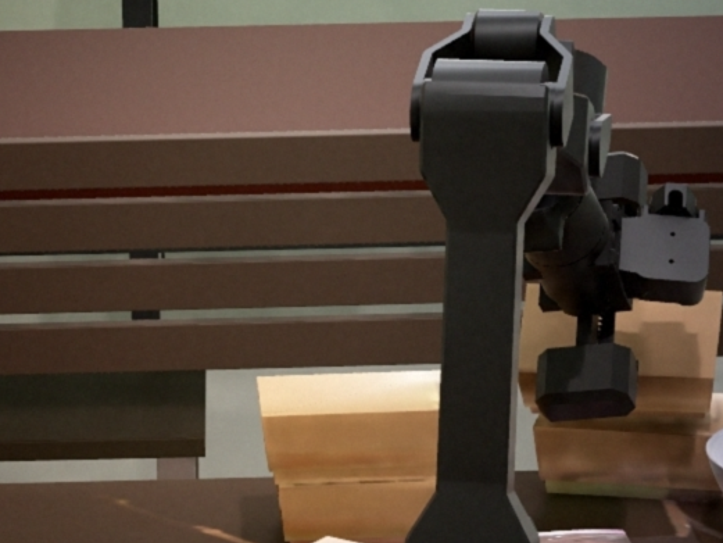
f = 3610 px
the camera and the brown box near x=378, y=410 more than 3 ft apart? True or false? True
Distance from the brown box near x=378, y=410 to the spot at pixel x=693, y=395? About 0.7 ft
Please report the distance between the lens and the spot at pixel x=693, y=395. About 7.8 ft
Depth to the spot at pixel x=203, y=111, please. About 11.2 ft
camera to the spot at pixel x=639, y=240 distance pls About 7.6 ft
